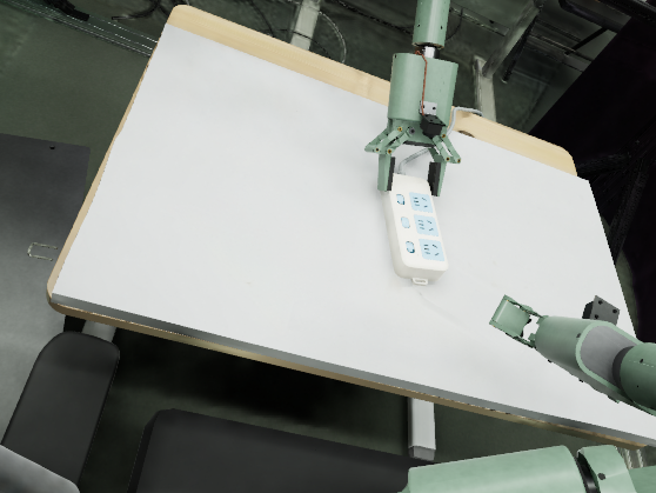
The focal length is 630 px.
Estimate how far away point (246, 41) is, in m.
1.07
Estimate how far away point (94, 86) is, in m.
1.71
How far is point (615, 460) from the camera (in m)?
0.35
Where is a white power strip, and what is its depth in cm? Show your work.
Pixel: (420, 238)
Opposite edges: (388, 234), (438, 222)
Size in pixels = √((438 - 388)² + (234 - 222)²) = 51 px
Physical size ≈ 7.6 cm
Depth = focal length × physical size / size in pixels = 630 × 7.6 / 51 = 93.9 cm
